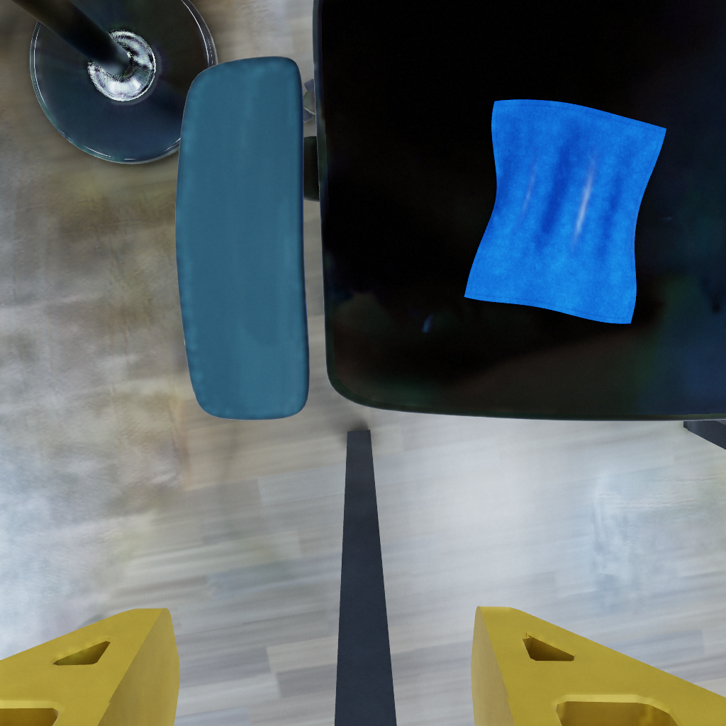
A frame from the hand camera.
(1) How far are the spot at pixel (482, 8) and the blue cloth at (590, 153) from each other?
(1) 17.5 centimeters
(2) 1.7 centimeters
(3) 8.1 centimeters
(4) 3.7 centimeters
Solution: 1
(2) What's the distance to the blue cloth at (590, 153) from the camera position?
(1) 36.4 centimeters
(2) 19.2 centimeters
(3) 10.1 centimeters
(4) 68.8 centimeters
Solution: 4
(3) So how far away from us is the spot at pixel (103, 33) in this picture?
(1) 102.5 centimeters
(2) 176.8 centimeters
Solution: 1
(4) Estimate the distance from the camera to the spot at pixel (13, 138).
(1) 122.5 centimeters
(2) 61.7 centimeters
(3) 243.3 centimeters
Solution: 1
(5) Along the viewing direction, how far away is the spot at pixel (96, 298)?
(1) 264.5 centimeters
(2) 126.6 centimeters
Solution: 2
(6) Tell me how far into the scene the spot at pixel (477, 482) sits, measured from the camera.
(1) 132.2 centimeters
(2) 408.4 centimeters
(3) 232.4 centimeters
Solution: 1
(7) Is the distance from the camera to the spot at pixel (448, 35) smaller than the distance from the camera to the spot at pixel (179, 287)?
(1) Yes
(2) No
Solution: 2
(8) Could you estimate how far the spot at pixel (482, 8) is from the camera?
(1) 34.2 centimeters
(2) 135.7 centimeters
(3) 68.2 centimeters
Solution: 3
